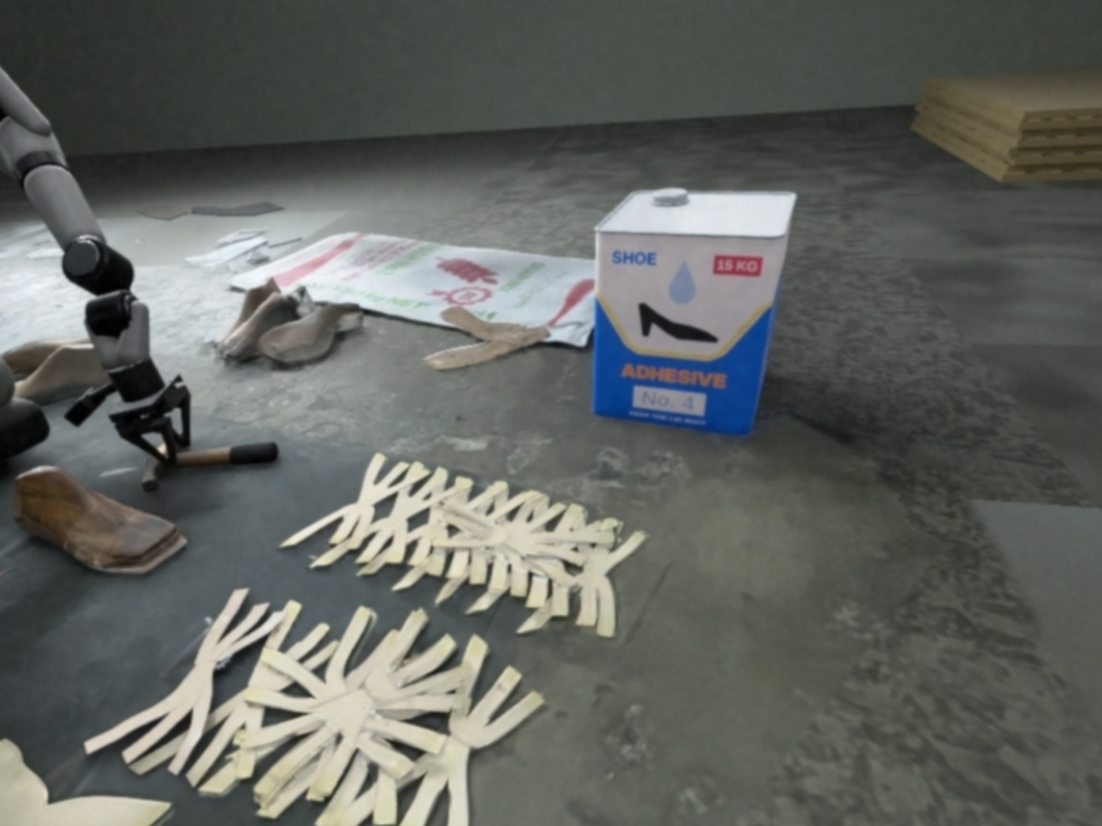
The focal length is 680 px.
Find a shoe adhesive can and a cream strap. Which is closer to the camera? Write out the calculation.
Shoe adhesive can: at (683, 321), depth ≈ 87.8 cm
Cream strap: at (471, 732), depth ≈ 57.1 cm
Comparison: 57.1 < 87.8
Closer to the camera: cream strap
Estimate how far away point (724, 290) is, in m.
0.836
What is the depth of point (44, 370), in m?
1.205
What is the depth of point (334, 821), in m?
0.515
